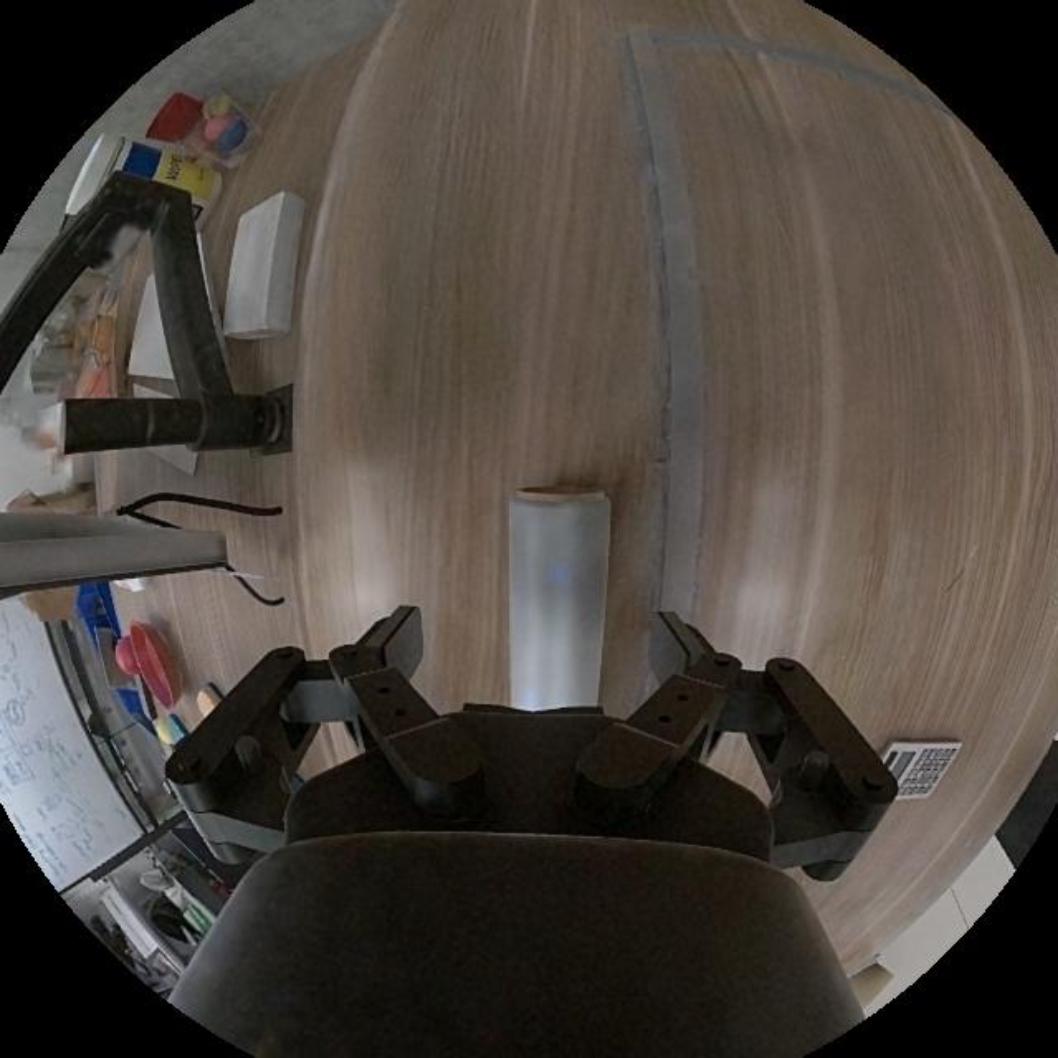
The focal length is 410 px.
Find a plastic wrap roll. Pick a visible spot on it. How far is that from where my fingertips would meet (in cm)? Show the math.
Where the fingertips would meet: pixel (536, 628), depth: about 15.1 cm
Plastic wrap roll: pixel (561, 564), depth: about 17.0 cm
Ahead = object depth - fingertip depth = 17.0 - 15.1 = 1.9 cm
Right of the fingertips: about 1.1 cm
Down from the fingertips: about -2.3 cm
Straight-line distance = sqrt(ahead^2 + right^2 + down^2) = sqrt(1.9^2 + 1.1^2 + (-2.3)^2) = 3.2 cm
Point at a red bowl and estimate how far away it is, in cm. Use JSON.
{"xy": [159, 670], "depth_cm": 48.6}
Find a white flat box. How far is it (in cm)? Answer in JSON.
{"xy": [266, 313], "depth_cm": 26.0}
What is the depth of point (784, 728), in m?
0.089
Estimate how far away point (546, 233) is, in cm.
18.8
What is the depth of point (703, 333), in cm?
17.7
